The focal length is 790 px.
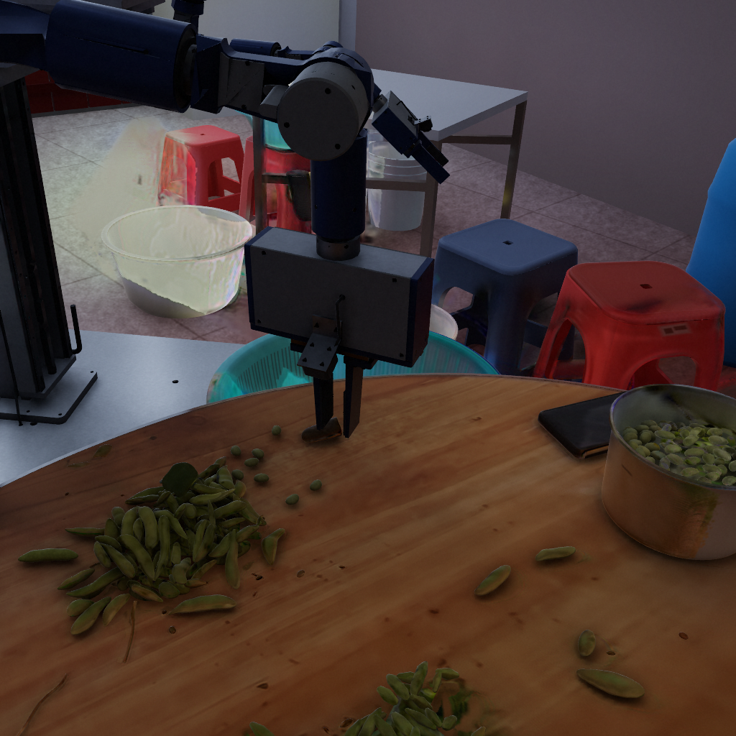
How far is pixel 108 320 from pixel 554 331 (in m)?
1.401

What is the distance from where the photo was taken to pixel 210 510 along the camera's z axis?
0.649 metres

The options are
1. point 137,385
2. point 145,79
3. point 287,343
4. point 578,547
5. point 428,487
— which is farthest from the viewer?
point 137,385

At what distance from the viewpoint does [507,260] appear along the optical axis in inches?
77.03

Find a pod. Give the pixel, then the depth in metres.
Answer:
(602, 678), 0.553 metres

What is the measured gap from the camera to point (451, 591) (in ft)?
2.050

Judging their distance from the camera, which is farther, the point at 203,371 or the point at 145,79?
the point at 203,371

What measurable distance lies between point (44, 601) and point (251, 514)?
6.73 inches

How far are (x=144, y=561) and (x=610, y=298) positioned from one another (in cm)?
137.7

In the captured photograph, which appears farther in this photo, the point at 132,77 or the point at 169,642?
the point at 169,642

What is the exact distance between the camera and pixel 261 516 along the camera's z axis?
2.201 feet

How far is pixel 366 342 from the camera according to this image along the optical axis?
2.171ft

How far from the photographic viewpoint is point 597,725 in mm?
529

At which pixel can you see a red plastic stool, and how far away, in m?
(671, 304), 1.732 m

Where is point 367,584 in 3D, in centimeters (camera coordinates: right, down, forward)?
(0.0, 17.3, 62.6)

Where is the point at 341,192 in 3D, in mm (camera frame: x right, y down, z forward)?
(-20, -134, 600)

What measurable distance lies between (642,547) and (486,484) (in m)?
0.147

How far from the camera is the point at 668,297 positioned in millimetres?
1759

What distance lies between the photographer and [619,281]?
1825 mm
